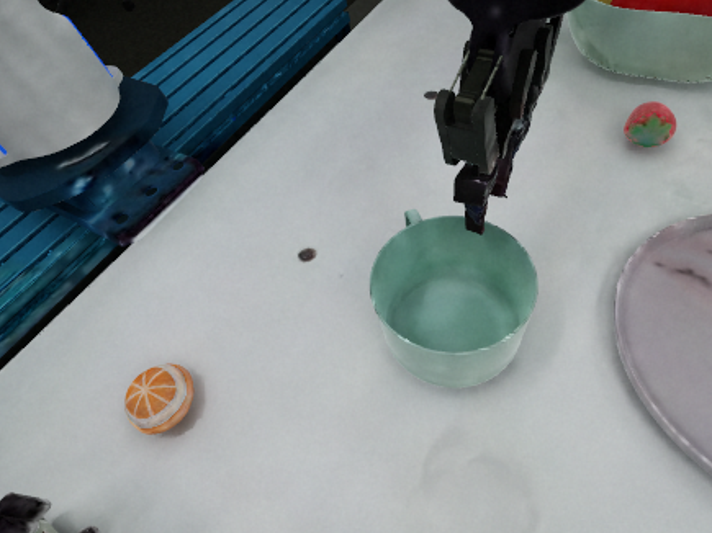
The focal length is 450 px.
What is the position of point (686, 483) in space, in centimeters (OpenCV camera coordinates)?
(23.6, 15.4, 31.0)

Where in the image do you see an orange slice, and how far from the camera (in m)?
(156, 406), 0.381 m

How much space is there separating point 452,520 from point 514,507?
0.151 ft

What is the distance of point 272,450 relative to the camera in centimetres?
37.6

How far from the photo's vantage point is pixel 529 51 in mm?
231

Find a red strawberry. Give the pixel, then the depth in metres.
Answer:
(652, 129), 0.458 metres

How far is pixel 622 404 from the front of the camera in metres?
0.346

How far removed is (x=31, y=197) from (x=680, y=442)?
629mm

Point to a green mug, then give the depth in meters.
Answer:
[447, 321], 0.408 meters

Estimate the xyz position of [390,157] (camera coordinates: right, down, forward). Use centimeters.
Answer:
(4.5, -13.6, 55.2)

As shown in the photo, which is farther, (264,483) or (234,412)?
(234,412)

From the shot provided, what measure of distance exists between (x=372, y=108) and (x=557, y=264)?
1.099ft

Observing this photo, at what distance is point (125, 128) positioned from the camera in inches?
20.76

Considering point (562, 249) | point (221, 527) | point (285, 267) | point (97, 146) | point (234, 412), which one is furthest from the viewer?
point (97, 146)

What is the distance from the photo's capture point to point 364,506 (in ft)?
1.117

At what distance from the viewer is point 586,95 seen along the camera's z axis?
1.826ft

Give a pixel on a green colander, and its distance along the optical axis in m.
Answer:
(639, 49), 0.504 m

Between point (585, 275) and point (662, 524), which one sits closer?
point (662, 524)

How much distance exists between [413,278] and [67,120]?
15.80 inches

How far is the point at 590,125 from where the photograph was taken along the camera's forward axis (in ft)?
1.725

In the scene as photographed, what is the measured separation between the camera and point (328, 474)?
0.357 meters
